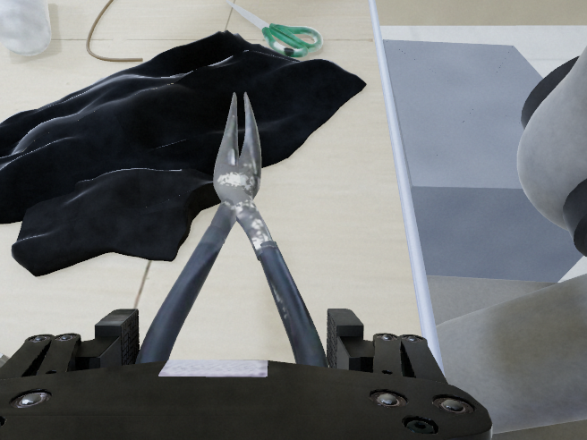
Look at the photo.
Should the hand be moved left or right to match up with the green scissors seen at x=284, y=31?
Easy: right.
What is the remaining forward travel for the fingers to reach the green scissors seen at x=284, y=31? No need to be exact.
About 34 centimeters along the axis.
